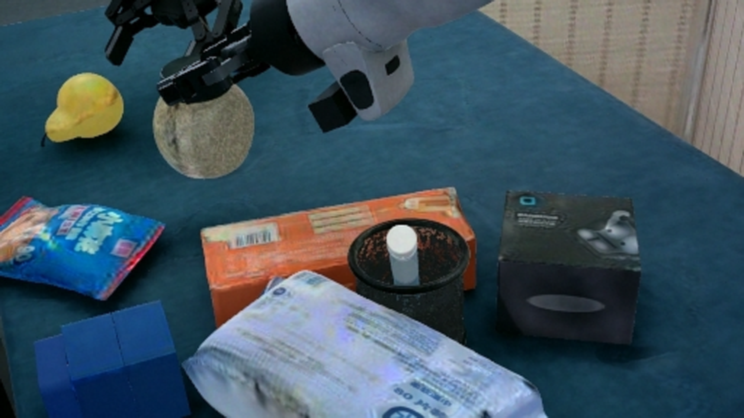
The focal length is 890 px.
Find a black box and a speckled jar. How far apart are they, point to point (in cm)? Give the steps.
Black box: pixel (579, 238), depth ≈ 69.6 cm
Speckled jar: pixel (201, 134), depth ≈ 76.4 cm
Difference across the image ≈ 32.0 cm
Depth difference = 76.4 − 69.6 = 6.8 cm
Distance = √(difference across the image² + depth difference²) = √(32.0² + 6.8²) = 32.7 cm
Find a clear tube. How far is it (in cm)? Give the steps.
Pixel: (401, 270)
Edges: (390, 268), (418, 265)
Apparent span = √((418 − 390)² + (268 − 265)²) = 28 px
Physical span ≈ 1.9 cm
Depth = focal length × physical span / apparent span = 890 × 1.9 / 28 = 60.4 cm
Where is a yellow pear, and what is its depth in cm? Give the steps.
Pixel: (79, 106)
Edges: (73, 76), (84, 137)
Apparent span = √((84 − 73)² + (137 − 76)²) = 62 px
Physical span ≈ 6.9 cm
Depth = focal length × physical span / apparent span = 890 × 6.9 / 62 = 99.0 cm
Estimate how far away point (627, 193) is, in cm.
87.8
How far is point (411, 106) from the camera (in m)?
1.057
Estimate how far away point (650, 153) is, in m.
0.940
